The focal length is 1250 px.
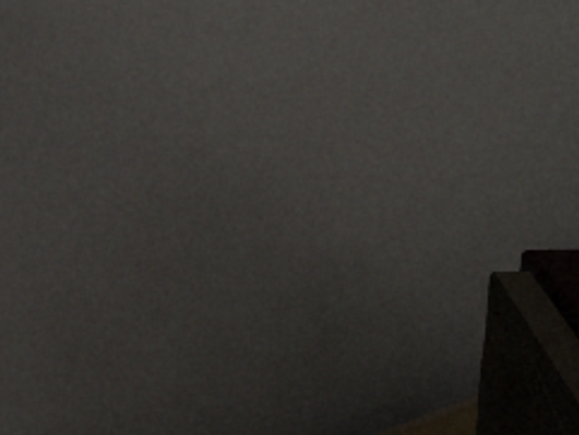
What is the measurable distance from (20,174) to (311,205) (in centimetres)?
3.6

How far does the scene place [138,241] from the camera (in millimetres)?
148

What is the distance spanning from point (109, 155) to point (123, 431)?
0.034 metres

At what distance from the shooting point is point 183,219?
5.88 inches

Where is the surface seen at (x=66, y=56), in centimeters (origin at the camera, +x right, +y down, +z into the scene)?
(-2.6, -1.8, 14.2)

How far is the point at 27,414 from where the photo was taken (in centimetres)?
14.7

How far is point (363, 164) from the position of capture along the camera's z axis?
0.509ft

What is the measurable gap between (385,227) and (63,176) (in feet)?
0.135

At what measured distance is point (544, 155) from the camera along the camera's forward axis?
163mm

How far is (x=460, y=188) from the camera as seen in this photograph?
16.0 cm

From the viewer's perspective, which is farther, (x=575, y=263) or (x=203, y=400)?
(x=203, y=400)

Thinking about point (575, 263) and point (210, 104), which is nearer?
point (575, 263)

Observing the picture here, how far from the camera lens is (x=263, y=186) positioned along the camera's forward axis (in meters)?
0.152

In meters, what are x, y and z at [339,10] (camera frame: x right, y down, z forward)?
(0.006, -0.025, 0.151)

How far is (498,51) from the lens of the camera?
0.158 metres

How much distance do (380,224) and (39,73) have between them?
0.046 m

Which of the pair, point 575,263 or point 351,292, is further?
point 351,292

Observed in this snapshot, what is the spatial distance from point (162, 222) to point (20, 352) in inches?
0.89

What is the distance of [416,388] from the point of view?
0.533ft

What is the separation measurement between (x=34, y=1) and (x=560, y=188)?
0.072 m

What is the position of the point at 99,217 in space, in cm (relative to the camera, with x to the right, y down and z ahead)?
(-2.2, 0.0, 14.6)
